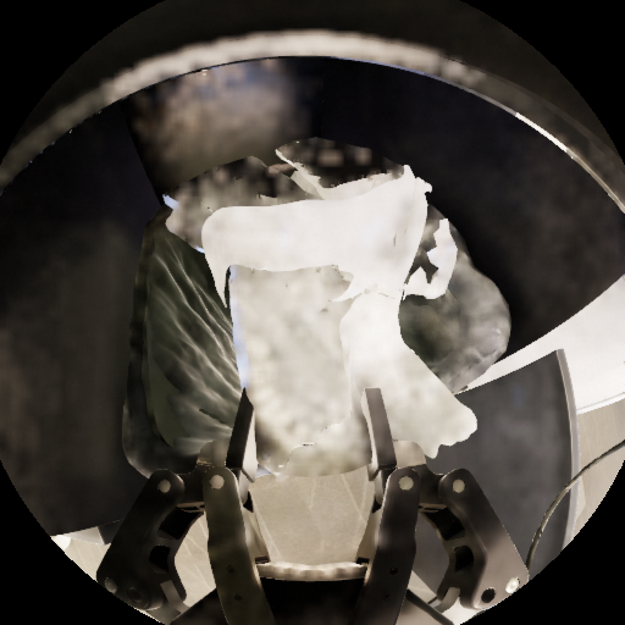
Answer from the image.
Operator: The spot at pixel (x=140, y=277) — depth? In metres, please.
Robot: Along the camera's viewing axis, the spot at pixel (x=140, y=277) is 0.229 m out.
Operator: The spot at pixel (x=307, y=247) — depth? In metres, please.
Robot: The camera depth at the spot at pixel (x=307, y=247) is 0.065 m.
Operator: The spot at pixel (x=454, y=159) closer than 0.1 m to the lens?
Robot: no
Operator: i need the depth for the spot at pixel (x=88, y=352)
In metres, please.
Robot: The spot at pixel (x=88, y=352) sits 0.145 m from the camera.
Operator: please estimate depth for the spot at pixel (x=396, y=210)
In metres, please.
Robot: Looking through the camera, the spot at pixel (x=396, y=210) is about 0.072 m away.
Operator: Tell me which of the spot at pixel (x=298, y=68) and the spot at pixel (x=303, y=490) sits nearer to the lens.
Robot: Between the spot at pixel (x=298, y=68) and the spot at pixel (x=303, y=490), the one closer to the camera is the spot at pixel (x=298, y=68).
